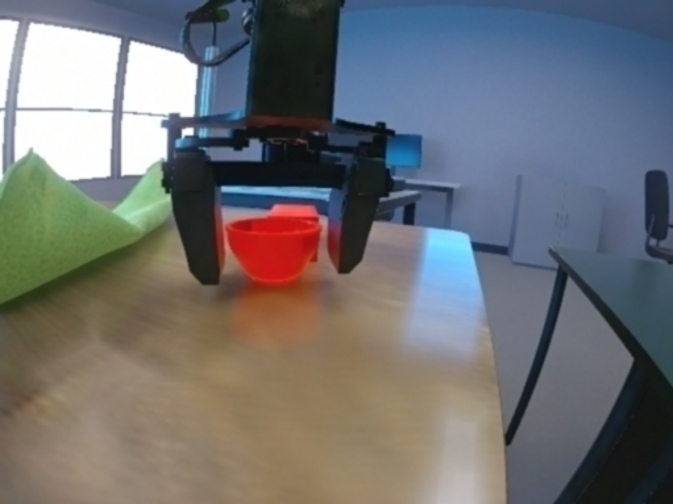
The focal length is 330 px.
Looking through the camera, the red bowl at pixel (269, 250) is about 13.7 centimetres away.
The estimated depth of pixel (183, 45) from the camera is 9.6 centimetres.
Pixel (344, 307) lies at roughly 13.2 centimetres from the camera.
